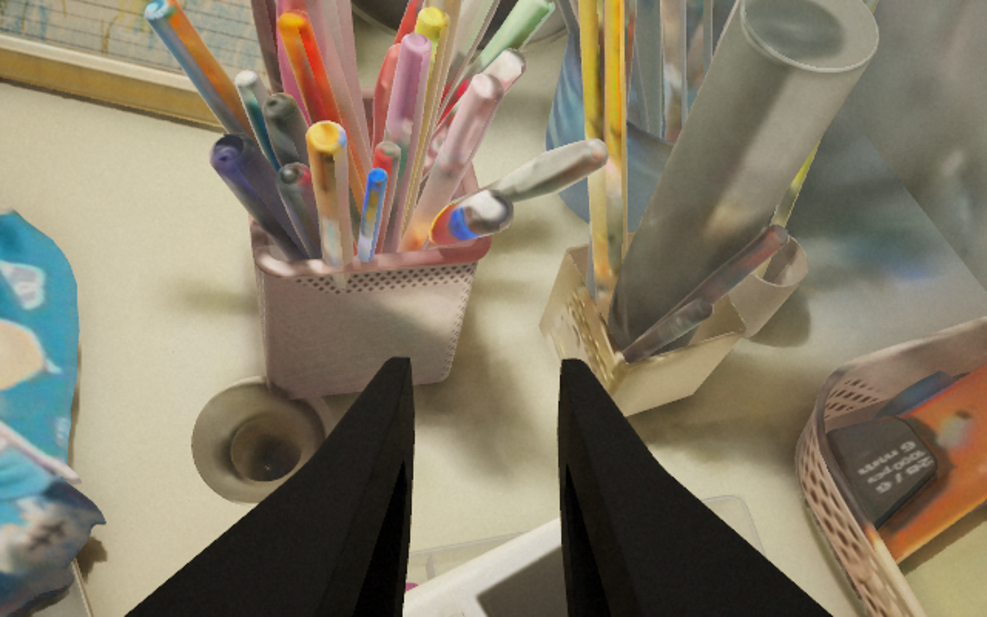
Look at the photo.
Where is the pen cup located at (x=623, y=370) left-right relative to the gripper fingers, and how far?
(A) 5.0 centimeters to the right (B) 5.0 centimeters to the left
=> A
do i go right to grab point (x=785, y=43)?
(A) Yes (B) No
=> A
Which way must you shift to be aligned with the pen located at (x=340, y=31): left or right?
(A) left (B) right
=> A
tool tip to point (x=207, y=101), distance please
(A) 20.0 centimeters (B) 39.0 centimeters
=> A
